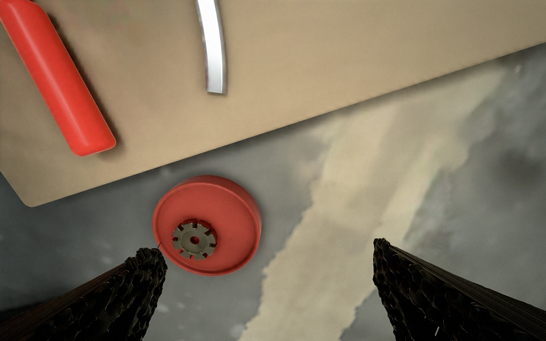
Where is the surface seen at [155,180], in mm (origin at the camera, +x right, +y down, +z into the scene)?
(-104, 9, 193)

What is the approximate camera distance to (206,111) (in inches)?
5.88

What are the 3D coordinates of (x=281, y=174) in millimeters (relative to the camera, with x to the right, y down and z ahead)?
(7, 4, 187)

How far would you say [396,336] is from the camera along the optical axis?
0.080m

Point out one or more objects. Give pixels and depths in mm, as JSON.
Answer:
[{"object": "red screwdriver", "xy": [64, 82], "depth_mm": 129}, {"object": "grey notched disc", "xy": [191, 226], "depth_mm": 178}]

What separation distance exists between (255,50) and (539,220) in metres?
0.278

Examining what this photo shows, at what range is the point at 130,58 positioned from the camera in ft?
0.462

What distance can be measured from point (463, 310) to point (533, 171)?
0.698 feet

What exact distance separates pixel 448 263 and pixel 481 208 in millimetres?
60

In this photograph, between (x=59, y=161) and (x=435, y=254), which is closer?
(x=59, y=161)

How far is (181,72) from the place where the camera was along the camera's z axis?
142 millimetres

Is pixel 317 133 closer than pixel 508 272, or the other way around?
pixel 317 133

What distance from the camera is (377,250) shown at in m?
0.090

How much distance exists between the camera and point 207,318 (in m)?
0.241

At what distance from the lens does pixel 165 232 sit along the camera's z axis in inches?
7.48

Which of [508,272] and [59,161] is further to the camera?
[508,272]

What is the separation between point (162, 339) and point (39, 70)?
28.6 centimetres

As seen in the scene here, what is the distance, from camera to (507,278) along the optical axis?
211 millimetres
